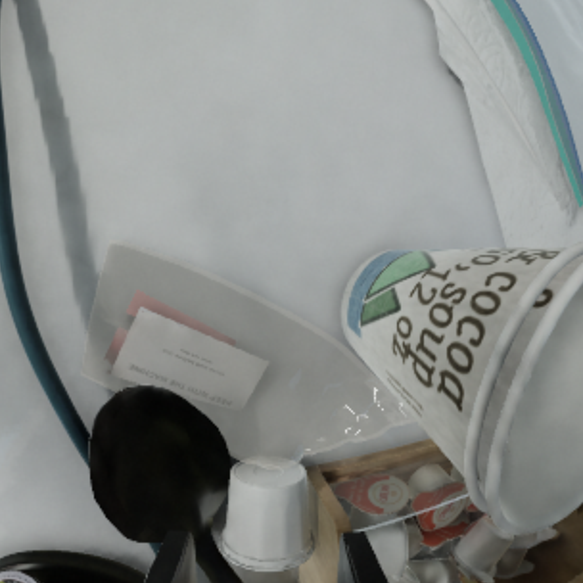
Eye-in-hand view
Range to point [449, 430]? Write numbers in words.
ten centimetres
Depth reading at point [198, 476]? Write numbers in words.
nineteen centimetres
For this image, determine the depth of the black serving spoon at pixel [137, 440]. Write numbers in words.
seventeen centimetres
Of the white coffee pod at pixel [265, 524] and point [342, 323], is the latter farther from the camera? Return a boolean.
true
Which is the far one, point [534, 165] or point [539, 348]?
point [534, 165]
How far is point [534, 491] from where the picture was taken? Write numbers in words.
eleven centimetres
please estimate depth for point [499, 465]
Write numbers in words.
eight centimetres
